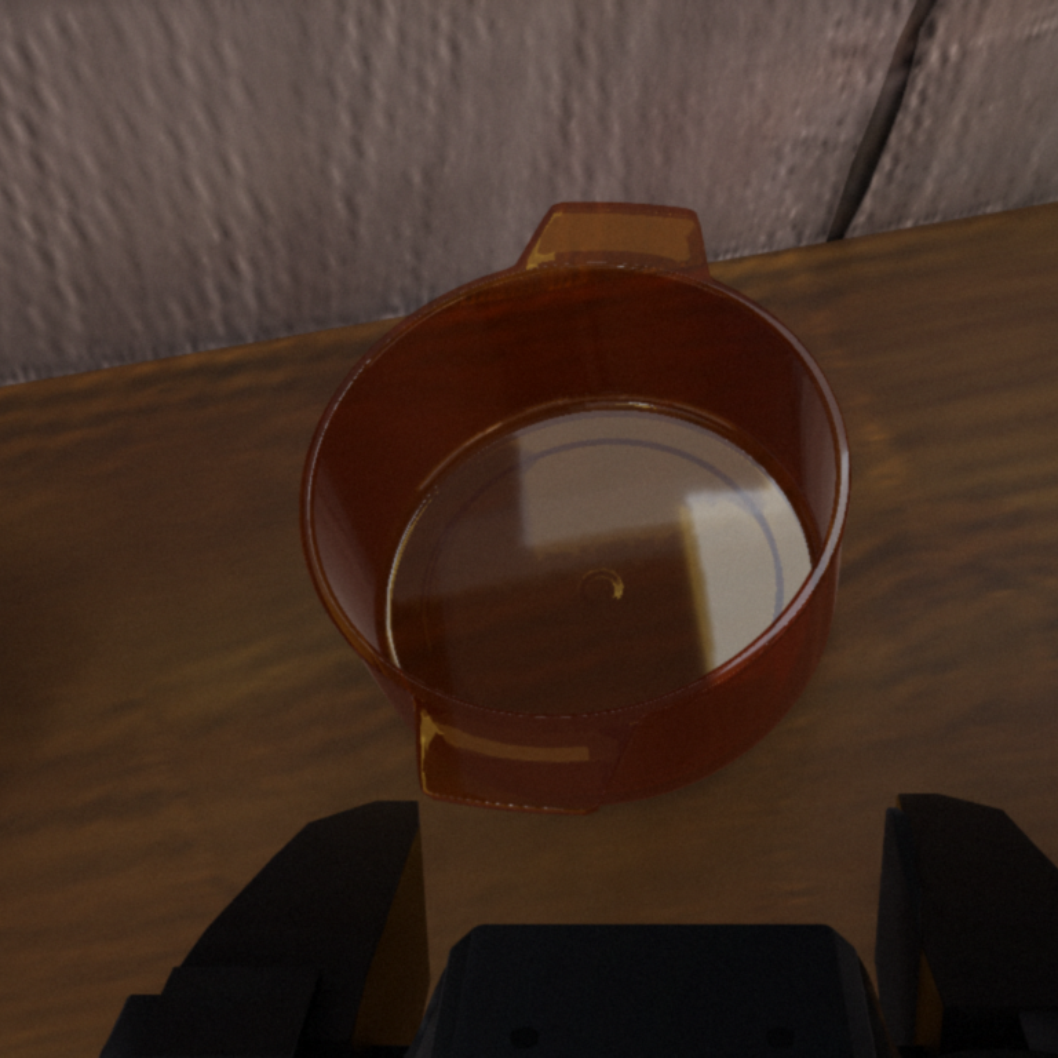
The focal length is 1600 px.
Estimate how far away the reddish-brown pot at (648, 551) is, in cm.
26.1
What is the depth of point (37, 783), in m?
0.269
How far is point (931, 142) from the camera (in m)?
0.295
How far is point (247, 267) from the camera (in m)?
0.296
